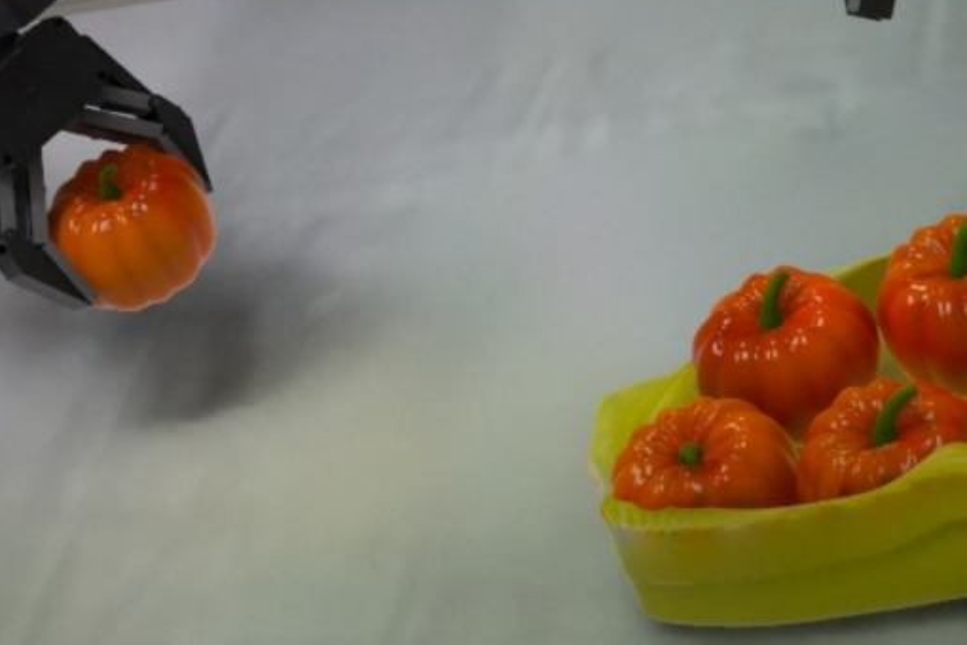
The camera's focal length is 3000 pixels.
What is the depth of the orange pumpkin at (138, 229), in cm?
159.6
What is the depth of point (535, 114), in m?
1.67
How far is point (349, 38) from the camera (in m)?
1.80
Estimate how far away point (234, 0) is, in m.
1.88
